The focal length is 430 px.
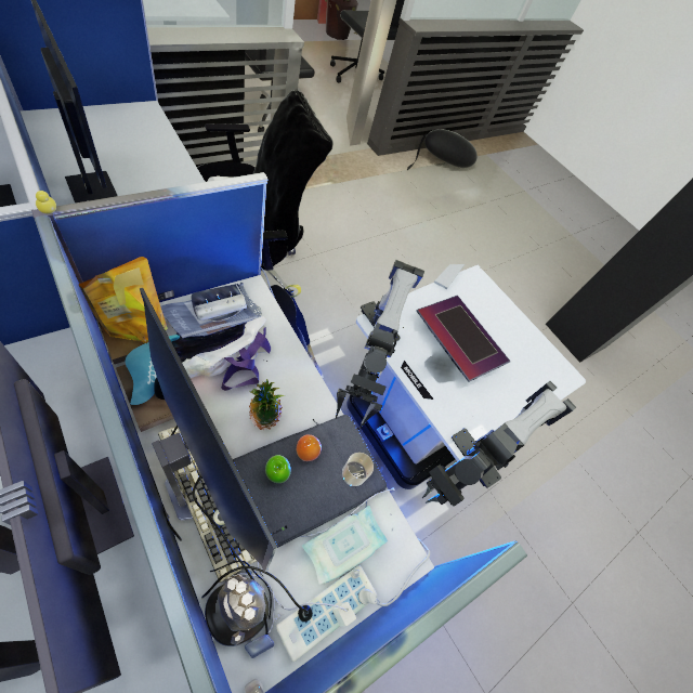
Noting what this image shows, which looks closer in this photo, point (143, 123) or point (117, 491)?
point (117, 491)

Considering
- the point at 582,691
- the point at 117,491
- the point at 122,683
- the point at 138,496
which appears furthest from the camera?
the point at 582,691

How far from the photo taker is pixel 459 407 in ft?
5.10

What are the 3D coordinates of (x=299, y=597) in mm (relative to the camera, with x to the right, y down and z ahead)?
(-125, 665, 1130)

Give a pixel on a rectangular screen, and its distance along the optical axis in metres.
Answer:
(463,343), 1.658 metres

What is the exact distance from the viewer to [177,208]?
125.7 centimetres

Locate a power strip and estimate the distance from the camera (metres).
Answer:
[323, 616], 1.091 metres

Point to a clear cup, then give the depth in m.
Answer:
[358,465], 1.333 m

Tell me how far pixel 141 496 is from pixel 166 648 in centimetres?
51.0

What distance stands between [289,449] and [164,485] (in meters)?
0.37

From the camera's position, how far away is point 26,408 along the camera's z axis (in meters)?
0.88

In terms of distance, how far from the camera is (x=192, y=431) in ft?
2.84

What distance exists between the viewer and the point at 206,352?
54.47 inches

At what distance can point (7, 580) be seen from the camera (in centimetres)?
102.1

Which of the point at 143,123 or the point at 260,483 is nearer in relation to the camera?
the point at 260,483

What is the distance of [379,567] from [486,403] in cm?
70.9

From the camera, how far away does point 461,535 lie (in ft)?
6.72

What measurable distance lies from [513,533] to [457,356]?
1092 millimetres

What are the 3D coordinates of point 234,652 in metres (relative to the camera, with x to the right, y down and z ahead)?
(-0.273, 0.745, 1.038)

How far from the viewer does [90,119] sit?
78.69 inches

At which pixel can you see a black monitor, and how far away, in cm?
(233, 515), 79.8 cm
